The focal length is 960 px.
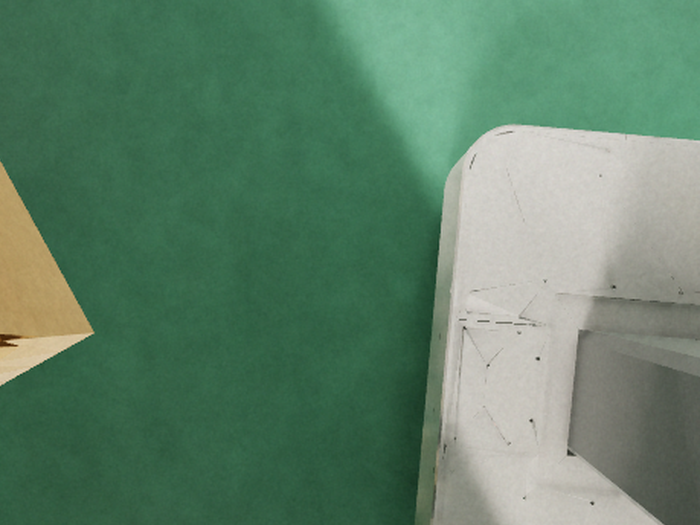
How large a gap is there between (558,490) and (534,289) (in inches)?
7.71

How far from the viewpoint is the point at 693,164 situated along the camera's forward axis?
91.0cm

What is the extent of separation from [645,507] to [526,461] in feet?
0.832

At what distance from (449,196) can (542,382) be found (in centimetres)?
23.5

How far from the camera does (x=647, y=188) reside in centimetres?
90.9

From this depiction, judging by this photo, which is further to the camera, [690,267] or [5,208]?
[690,267]

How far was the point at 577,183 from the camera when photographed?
909mm

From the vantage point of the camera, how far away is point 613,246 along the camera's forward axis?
2.980 ft

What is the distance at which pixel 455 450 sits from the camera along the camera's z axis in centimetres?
91.0

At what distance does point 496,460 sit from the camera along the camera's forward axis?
0.910 metres

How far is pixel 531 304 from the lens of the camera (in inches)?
35.87

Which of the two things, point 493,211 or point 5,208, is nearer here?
point 5,208

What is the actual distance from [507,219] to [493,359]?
5.29 inches

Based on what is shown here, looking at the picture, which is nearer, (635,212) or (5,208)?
(5,208)

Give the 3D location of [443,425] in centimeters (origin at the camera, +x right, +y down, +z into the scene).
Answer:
(8.9, 15.6, 90.8)

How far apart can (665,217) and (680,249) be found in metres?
0.034

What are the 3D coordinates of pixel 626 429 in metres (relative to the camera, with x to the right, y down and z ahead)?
(0.212, 0.128, 0.724)

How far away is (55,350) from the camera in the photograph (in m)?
0.402

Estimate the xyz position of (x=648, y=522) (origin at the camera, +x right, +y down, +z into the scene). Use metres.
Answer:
(0.289, 0.251, 0.905)

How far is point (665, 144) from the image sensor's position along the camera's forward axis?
0.909m

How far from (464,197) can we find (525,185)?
59 millimetres
